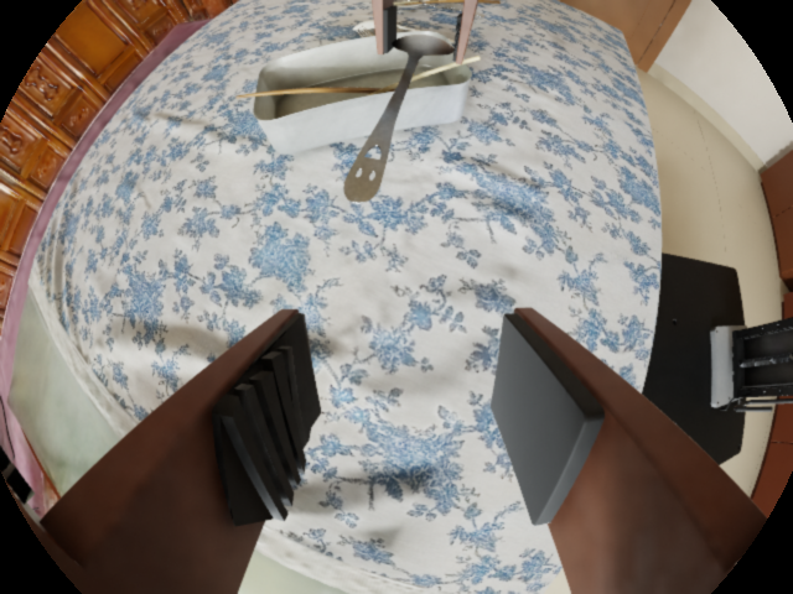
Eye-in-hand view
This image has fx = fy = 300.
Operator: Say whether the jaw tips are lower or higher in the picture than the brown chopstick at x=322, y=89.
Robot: Lower.
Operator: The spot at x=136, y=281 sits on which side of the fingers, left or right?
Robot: left
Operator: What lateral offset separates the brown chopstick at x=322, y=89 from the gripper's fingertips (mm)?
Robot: 85 to the left
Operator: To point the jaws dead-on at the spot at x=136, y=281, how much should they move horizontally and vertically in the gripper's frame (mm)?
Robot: 309 to the left / 23 down
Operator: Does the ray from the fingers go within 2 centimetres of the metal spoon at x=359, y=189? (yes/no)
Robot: No.
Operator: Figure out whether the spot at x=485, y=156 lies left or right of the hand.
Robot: right
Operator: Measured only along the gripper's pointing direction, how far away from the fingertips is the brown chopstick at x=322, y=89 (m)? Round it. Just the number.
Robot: 0.24
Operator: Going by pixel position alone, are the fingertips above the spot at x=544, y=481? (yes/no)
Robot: Yes.
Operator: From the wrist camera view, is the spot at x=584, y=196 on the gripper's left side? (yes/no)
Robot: No.
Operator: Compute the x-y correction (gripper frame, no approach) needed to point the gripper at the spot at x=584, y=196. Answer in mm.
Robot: 186 to the right / 60 up
